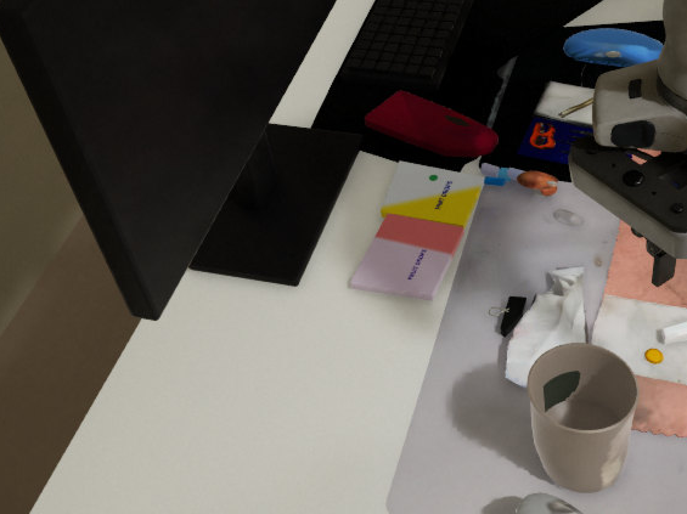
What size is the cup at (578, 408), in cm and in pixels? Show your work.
Physical span ≈ 13.2 cm
Endpoints: (563, 486), (591, 343)
Span in pixels = √((591 − 563)² + (486 − 343)²) = 146 px
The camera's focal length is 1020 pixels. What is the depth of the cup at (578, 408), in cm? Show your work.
Distance from the camera = focal length × physical span / span in pixels = 1020 × 13.2 / 146 = 92.2 cm
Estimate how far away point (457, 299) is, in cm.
106.9
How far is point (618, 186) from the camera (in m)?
0.71
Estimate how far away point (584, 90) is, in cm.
128.0
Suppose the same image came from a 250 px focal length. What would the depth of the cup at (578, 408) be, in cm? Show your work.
Distance from the camera = focal length × physical span / span in pixels = 250 × 13.2 / 146 = 22.6 cm
